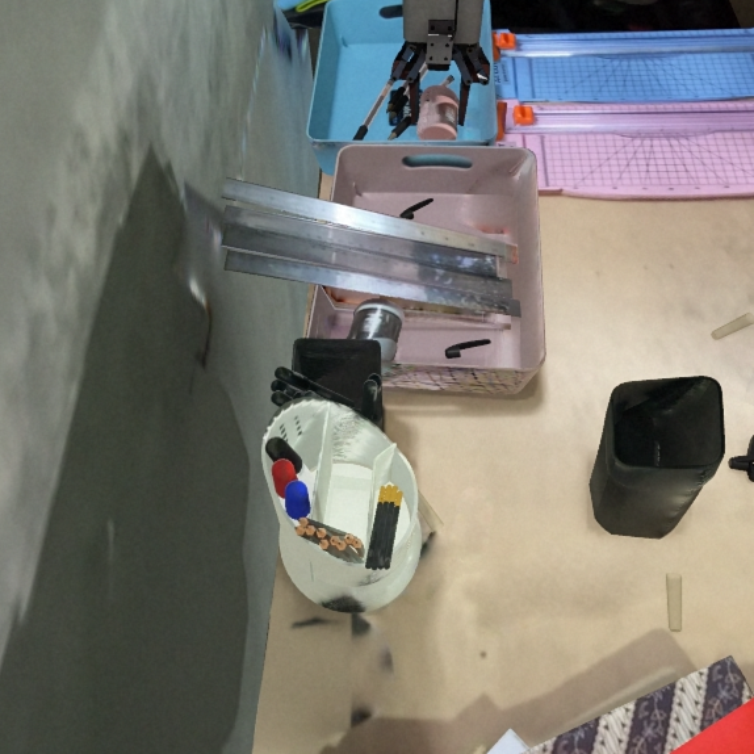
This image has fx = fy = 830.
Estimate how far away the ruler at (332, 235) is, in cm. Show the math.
Actual size ~ 30.5 cm
Opposite edges: (223, 215), (505, 267)
Size in the image = sqrt((505 - 223)**2 + (267 - 215)**2) = 287 px
Distance = focal length * actual size / size in the image = 830 * 30.5 / 287 = 88.2 cm
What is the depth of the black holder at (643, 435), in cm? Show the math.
Actual size ~ 9.5 cm
Opposite edges: (600, 441), (717, 468)
Size in the image = sqrt((717 - 600)**2 + (468 - 441)**2) = 120 px
Distance = focal length * actual size / size in the image = 830 * 9.5 / 120 = 65.7 cm
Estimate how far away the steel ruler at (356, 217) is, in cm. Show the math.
Actual size ~ 32.8 cm
Opposite edges: (223, 187), (517, 255)
Size in the image = sqrt((517 - 223)**2 + (255 - 187)**2) = 302 px
Distance = focal length * actual size / size in the image = 830 * 32.8 / 302 = 90.1 cm
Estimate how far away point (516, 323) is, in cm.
86.4
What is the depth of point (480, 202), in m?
0.969
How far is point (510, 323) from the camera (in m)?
0.851
